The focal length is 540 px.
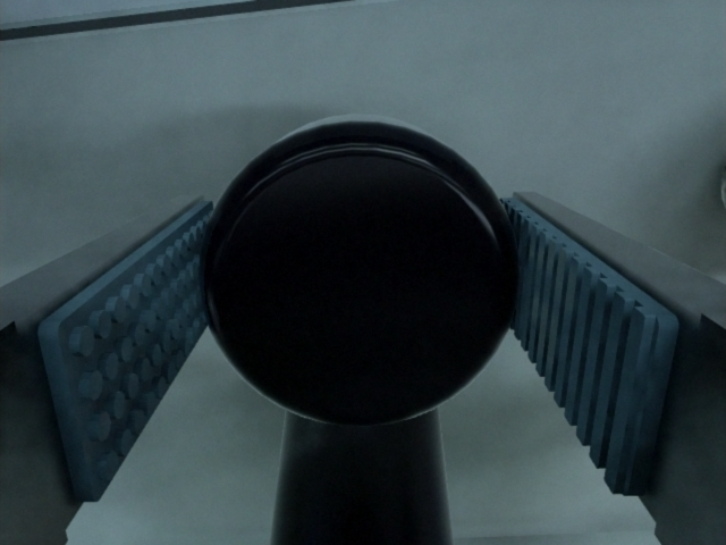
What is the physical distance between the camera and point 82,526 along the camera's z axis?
0.314m

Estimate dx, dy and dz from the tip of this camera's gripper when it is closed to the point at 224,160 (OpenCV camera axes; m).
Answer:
(-0.036, -0.024, 0.028)

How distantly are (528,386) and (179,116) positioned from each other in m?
0.161

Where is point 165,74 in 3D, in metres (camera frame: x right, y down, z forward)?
(-0.046, -0.046, 0.126)

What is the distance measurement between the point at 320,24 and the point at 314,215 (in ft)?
0.177

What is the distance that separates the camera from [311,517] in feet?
0.497

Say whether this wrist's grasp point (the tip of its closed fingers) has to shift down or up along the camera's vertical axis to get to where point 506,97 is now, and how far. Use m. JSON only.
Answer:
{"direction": "up", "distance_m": 0.037}

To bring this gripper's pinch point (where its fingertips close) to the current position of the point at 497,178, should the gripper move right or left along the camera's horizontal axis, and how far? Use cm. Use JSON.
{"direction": "right", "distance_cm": 3.7}

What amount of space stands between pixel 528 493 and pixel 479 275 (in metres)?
0.232

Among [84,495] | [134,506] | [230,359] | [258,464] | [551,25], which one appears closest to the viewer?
[84,495]

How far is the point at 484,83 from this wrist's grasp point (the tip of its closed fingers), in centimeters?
5.1

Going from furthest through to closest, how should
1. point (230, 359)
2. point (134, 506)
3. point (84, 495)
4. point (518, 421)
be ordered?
point (134, 506), point (518, 421), point (230, 359), point (84, 495)

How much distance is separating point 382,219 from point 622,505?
0.280 m

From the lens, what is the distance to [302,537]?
0.489 ft

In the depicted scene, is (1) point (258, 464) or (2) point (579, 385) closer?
(2) point (579, 385)

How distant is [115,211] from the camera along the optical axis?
15.4 centimetres

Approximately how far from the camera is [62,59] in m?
0.124

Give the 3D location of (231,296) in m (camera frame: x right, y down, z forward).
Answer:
(-0.023, 0.004, 0.093)

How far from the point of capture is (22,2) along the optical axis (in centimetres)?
12.0

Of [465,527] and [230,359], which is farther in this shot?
[465,527]

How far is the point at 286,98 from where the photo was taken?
0.130m

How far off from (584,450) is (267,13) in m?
0.228

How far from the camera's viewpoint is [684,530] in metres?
0.052

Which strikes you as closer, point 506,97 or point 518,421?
point 506,97

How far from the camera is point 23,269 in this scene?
170mm

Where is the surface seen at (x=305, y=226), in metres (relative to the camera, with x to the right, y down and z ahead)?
(-0.009, -0.008, 0.089)
